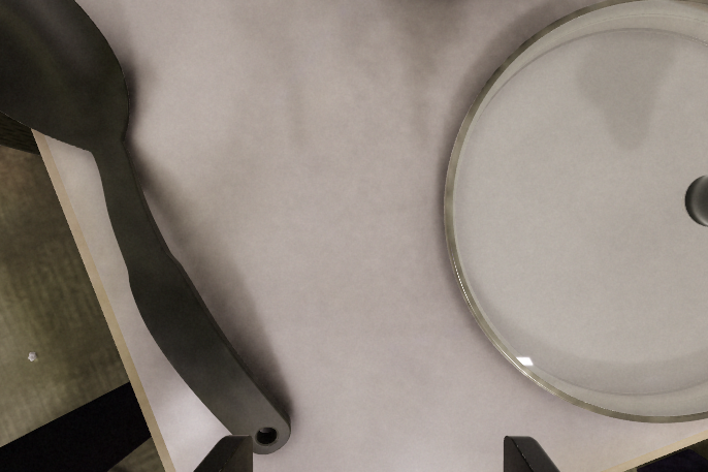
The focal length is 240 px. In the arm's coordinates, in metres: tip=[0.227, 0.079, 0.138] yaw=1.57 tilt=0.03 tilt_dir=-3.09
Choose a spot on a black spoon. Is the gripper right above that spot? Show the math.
Black spoon: pixel (85, 87)
Where the gripper would land: (383, 340)
Error right in the image ≈ -0.177 m
Error up in the image ≈ 0.152 m
Image right, in the arm's axes = (cos(yaw), sin(yaw)) = (cos(1.57), sin(1.57)) = (0.001, 1.000)
Image up, in the arm's axes = (-sin(yaw), cos(yaw)) = (-1.000, 0.001)
Move = error right * image right + error up * image up = -0.177 * (0.001, 1.000) + 0.152 * (-1.000, 0.001) = (-0.152, -0.177) m
Target = tip + move = (0.227, 0.079) + (-0.152, -0.177) = (0.075, -0.098) m
Distance to move = sqrt((-0.152)^2 + (-0.177)^2) = 0.233 m
Lined up (within 0.02 m)? 0.233 >= 0.02, so no
